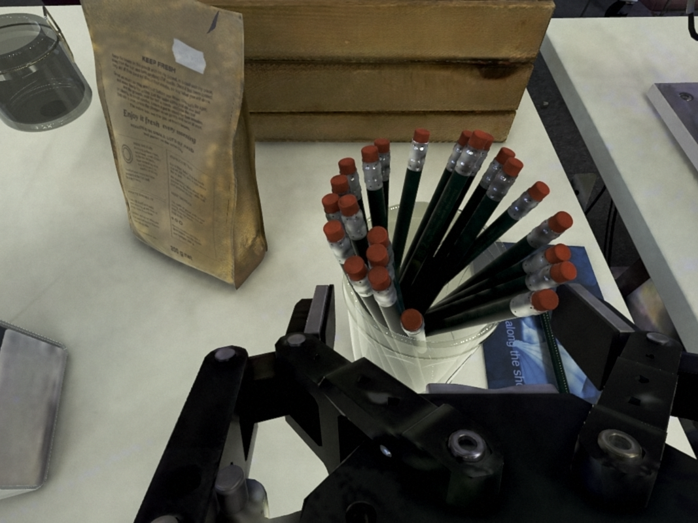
1. Can you tell how far the brown paper bag located at (167, 168) is from the camera?
Roughly 11.5 in from the viewpoint.
2. Find the depth of point (497, 59).
Roughly 14.2 in.
3. What depth would a depth sensor at the camera report for the clear glass jar located at (16, 63)?
I'd estimate 15.6 in.
4. In this picture, how far from the camera is point (616, 123)?
Roughly 16.7 in.
5. how far apart the clear glass jar located at (16, 63) and the brown paper bag located at (167, 168)
It comes to 9.9 in.
6. Camera distance of point (178, 64)?
9.8 in.
7. Point (662, 51) is how far from the camera?
The camera is 19.5 in from point (662, 51).
8. What's the camera's distance to point (689, 305)?
Somewhere near 12.2 in.
